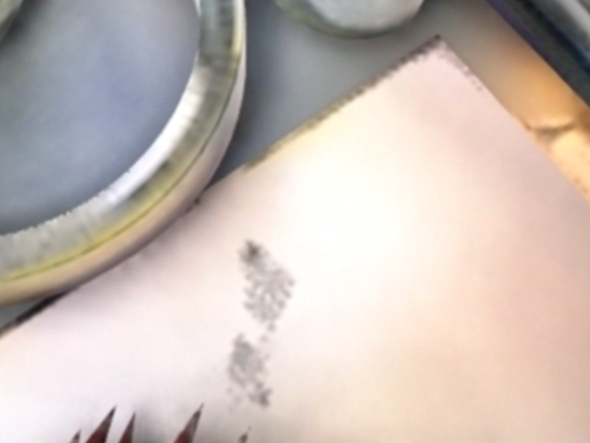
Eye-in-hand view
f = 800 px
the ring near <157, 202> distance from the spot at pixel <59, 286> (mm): 21
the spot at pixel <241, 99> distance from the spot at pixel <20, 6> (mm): 43
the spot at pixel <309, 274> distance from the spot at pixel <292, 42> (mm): 41
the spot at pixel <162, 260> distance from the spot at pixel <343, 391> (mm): 35
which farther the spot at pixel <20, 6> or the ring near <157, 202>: spot at pixel <20, 6>
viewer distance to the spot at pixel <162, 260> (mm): 126
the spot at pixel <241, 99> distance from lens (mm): 135
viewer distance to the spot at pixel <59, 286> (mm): 121
